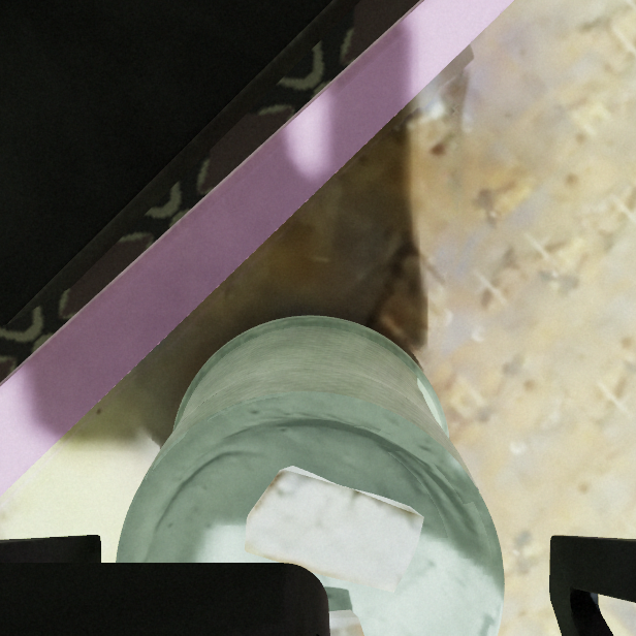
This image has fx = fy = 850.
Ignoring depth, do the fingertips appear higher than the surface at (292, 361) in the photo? No.
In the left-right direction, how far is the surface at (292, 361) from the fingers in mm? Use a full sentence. Measured sideways from the fingers, the position of the surface at (292, 361) is 7 millimeters to the left.
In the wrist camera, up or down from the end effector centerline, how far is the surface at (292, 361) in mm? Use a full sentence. For the arm to point straight at the surface at (292, 361), its up/down shift in the gripper's own frame is 44 millimeters up.
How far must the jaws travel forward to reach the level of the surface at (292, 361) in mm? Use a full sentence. Projected onto the approach axis, the distance from the fingertips to the surface at (292, 361) comes to 8 millimeters.
